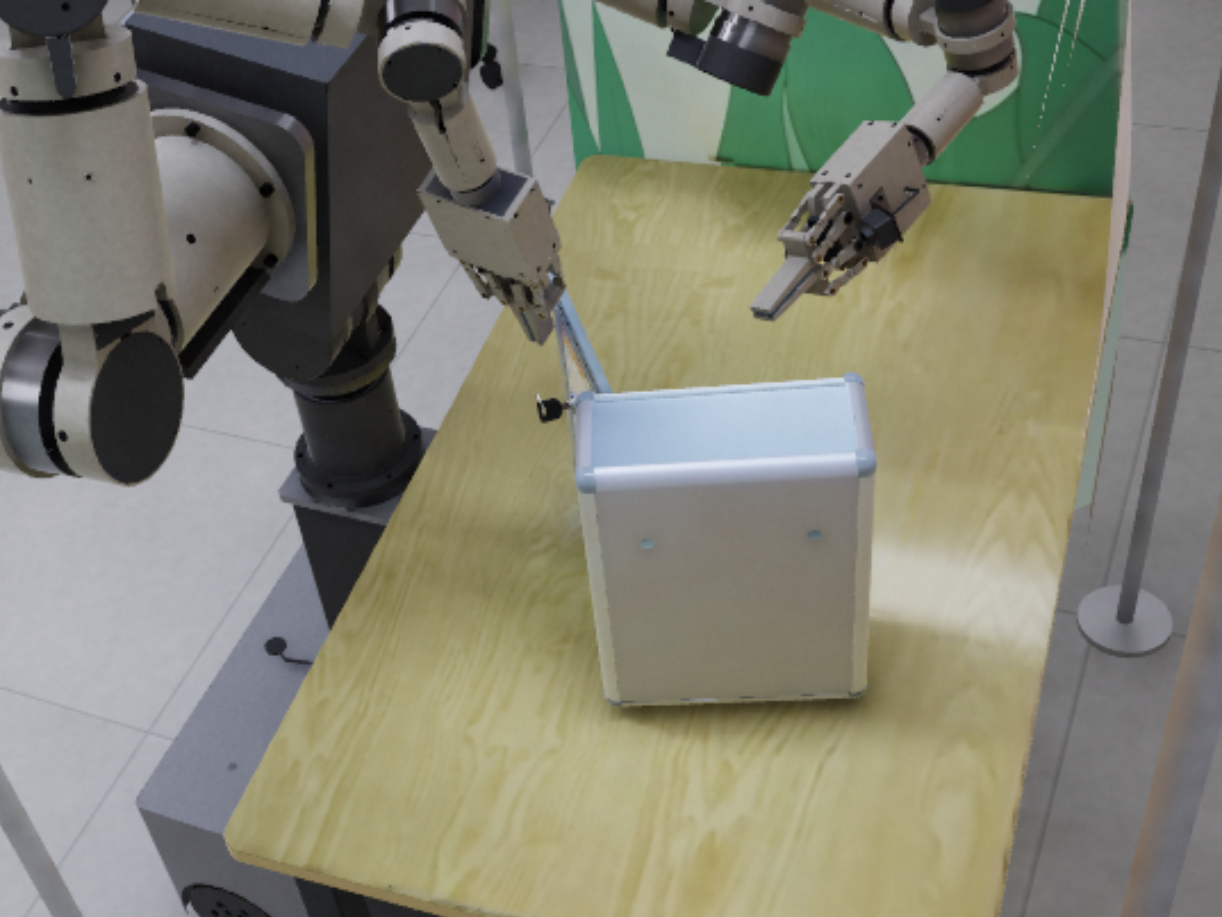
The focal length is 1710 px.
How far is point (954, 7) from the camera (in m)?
1.400
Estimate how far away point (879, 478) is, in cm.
157.8
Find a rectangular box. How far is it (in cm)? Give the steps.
Location: (761, 506)
Opposite edges: (578, 498), (875, 487)
Size in the image = √((875 - 578)² + (498 - 487)²) = 297 px
Actual size ≈ 21.1 cm
Depth = focal length · actual size / size in the image = 1710 · 21.1 / 297 = 121.5 cm
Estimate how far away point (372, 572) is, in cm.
160.2
